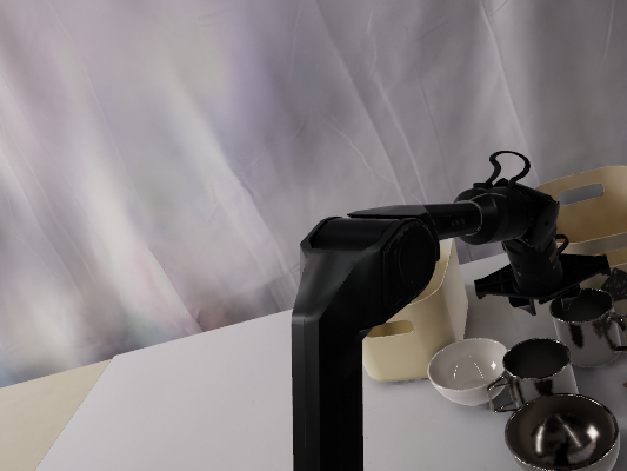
the steel mug at pixel x=548, y=359 observed depth: 2.7 feet
the spot at pixel x=154, y=232 observed depth: 4.4 feet
the spot at pixel x=461, y=387 observed depth: 2.9 feet
the spot at pixel x=441, y=156 observed depth: 4.0 feet
